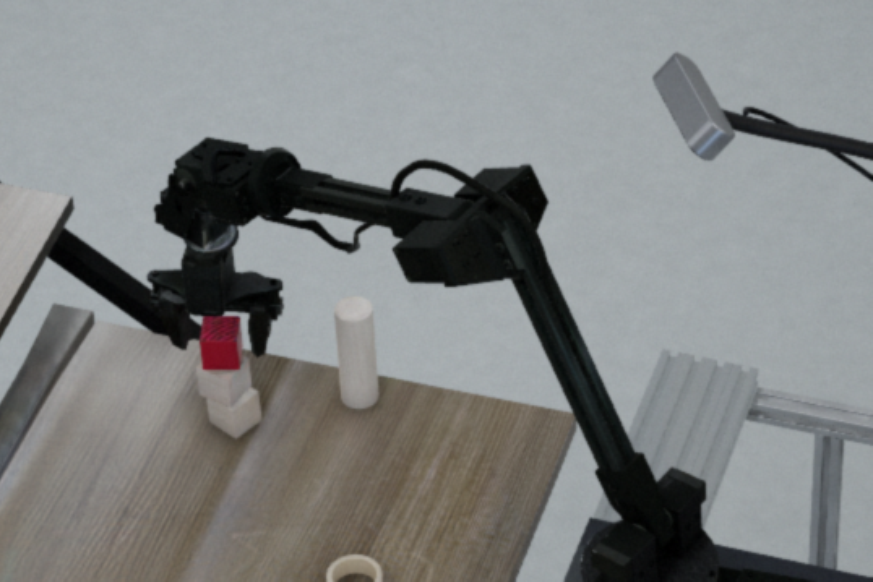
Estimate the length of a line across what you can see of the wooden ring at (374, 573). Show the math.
Physical size ~ 3.9 cm
Edges: (327, 568), (381, 568)
Apparent size = 381 - 327 = 54 px
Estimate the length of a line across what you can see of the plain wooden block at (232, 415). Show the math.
Physical size ~ 4.1 cm
Edges: (211, 422), (261, 407)
Apparent size = sqrt((261 - 211)**2 + (422 - 407)**2) = 52 px
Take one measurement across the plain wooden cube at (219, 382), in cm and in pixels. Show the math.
Physical size ~ 4.1 cm
Edges: (198, 385), (251, 379)
Apparent size = sqrt((251 - 198)**2 + (385 - 379)**2) = 53 px
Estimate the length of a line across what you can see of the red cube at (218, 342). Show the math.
Physical size ~ 3.2 cm
Edges: (199, 342), (241, 342)
Apparent size = 241 - 199 = 42 px
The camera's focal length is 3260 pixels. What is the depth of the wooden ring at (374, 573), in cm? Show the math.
Distance from the camera = focal length * physical size / apparent size = 3260 * 3.9 / 54 = 235.4 cm
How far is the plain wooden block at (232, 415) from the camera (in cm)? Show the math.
Distance from the camera = focal length * physical size / apparent size = 3260 * 4.1 / 52 = 257.0 cm
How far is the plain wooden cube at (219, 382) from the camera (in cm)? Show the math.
Distance from the camera = focal length * physical size / apparent size = 3260 * 4.1 / 53 = 252.2 cm
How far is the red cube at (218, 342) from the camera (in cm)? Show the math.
Distance from the camera = focal length * physical size / apparent size = 3260 * 3.2 / 42 = 248.4 cm
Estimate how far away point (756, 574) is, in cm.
231.1
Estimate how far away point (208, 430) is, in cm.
252.4
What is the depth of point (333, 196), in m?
2.273
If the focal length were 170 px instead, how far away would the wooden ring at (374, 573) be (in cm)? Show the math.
Distance from the camera = focal length * physical size / apparent size = 170 * 3.9 / 54 = 12.3 cm
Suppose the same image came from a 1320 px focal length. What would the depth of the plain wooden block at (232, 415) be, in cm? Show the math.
Distance from the camera = focal length * physical size / apparent size = 1320 * 4.1 / 52 = 104.1 cm
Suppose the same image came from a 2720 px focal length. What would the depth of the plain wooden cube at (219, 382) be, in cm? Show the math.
Distance from the camera = focal length * physical size / apparent size = 2720 * 4.1 / 53 = 210.4 cm
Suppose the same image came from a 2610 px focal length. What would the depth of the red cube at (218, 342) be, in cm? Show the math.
Distance from the camera = focal length * physical size / apparent size = 2610 * 3.2 / 42 = 198.9 cm
